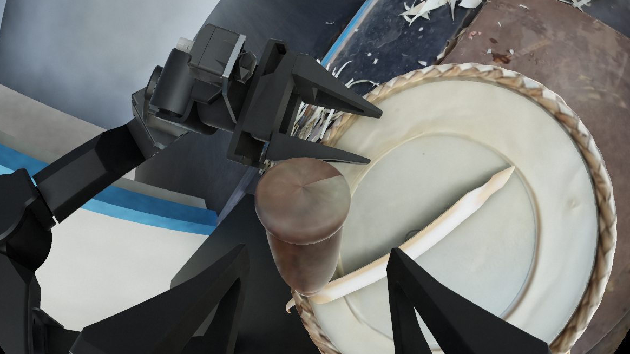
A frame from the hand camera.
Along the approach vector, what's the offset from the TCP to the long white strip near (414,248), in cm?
About 4.5 centimeters

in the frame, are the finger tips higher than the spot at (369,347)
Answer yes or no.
Yes

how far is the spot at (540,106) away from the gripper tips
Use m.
About 0.171 meters

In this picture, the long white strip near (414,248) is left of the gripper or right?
Right

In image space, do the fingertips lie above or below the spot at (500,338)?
Above

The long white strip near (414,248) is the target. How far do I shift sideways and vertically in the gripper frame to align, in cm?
Right: 6.6 centimeters / down: 4.1 centimeters

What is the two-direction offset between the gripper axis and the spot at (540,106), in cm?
Right: 15.0 centimeters / up: 6.1 centimeters

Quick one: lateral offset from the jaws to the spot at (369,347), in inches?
Right: 1.7 inches

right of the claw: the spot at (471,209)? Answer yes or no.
Yes

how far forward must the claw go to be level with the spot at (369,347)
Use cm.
About 0.8 centimeters

